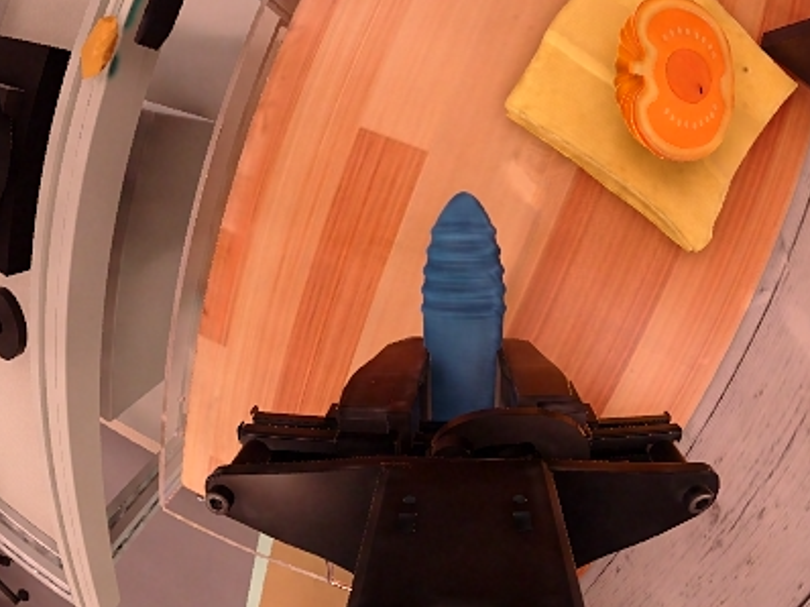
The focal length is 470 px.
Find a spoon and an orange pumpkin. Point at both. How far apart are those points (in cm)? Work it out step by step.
Spoon: at (450, 271), depth ≈ 12.0 cm
Orange pumpkin: at (678, 84), depth ≈ 14.1 cm
Offset in the image plane ≈ 10.5 cm
Depth offset = 14.1 - 12.0 = 2.1 cm
Total distance = √(offset in the image plane² + depth offset²) = √(10.5² + 2.1²) = 10.7 cm
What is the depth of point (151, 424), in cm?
57.5
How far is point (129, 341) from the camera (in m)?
0.42
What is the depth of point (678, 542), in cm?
17.8
